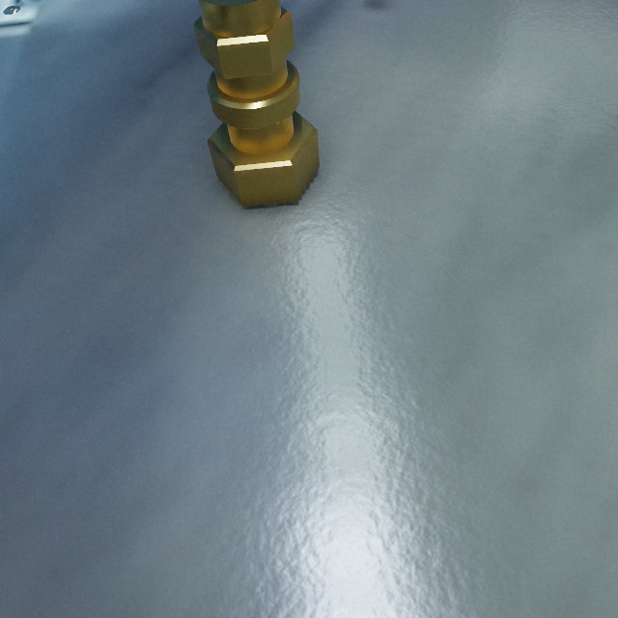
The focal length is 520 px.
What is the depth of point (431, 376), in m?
0.126
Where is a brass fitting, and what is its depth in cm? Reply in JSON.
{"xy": [241, 54], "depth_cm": 12.3}
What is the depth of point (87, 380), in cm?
13.1
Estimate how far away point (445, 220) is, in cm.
15.3
